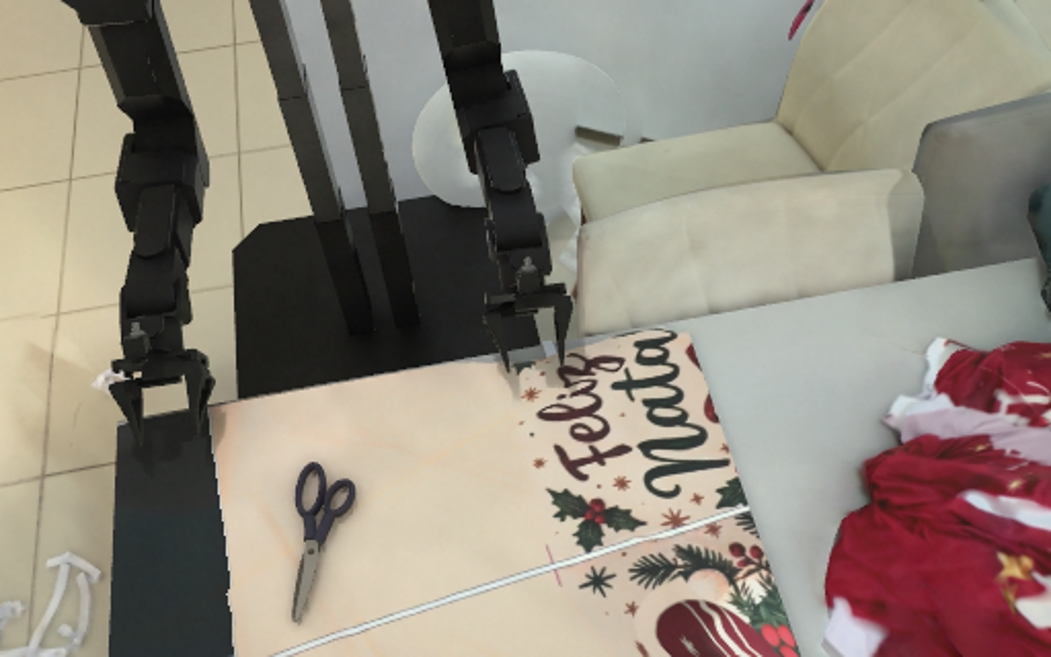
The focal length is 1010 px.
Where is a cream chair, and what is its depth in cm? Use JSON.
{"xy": [879, 210], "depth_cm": 136.2}
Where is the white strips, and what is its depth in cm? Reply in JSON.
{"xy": [33, 651], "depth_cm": 195.6}
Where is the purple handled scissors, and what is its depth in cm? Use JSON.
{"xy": [313, 545], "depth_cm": 121.2}
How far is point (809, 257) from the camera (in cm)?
139.9
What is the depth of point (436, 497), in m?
1.254
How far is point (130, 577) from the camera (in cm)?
120.9
